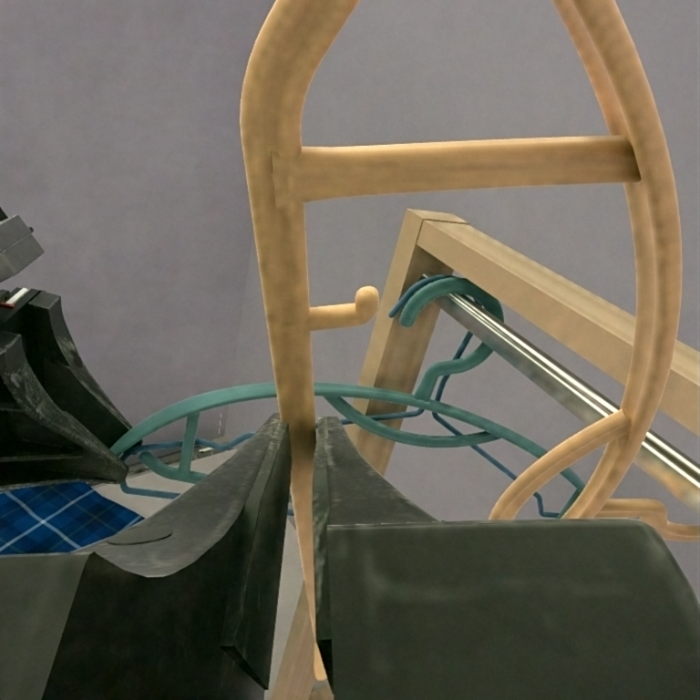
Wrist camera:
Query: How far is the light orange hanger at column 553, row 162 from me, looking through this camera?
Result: 8.4 cm
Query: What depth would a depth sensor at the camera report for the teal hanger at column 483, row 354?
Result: 32.0 cm
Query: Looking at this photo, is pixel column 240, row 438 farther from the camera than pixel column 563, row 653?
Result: yes
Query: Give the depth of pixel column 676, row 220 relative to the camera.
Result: 8.7 cm
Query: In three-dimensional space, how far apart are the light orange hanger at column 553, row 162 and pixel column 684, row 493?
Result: 16.2 cm
